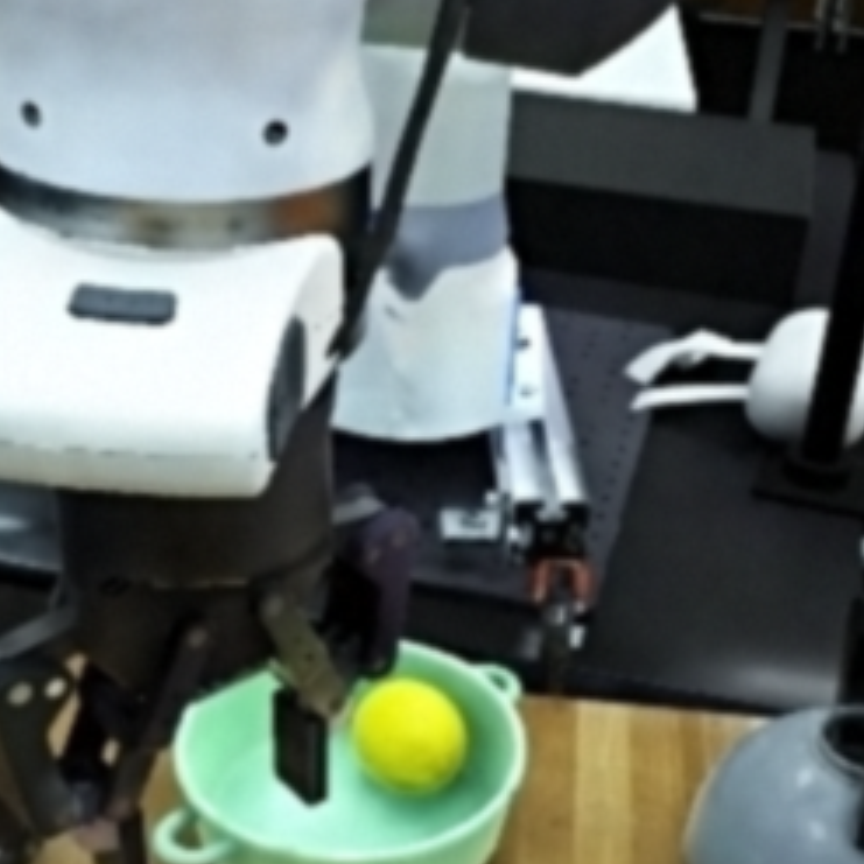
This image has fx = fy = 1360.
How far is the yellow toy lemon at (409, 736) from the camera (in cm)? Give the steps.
Physical span ~ 5.2 cm
Edge pixels: (409, 682), (409, 793)
Span in pixels = 793 - 682 = 111 px
Distance = focal length * physical span / span in pixels = 1360 * 5.2 / 111 = 63.7 cm
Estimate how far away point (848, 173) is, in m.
1.644
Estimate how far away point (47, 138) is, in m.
0.274
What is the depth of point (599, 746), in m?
0.700
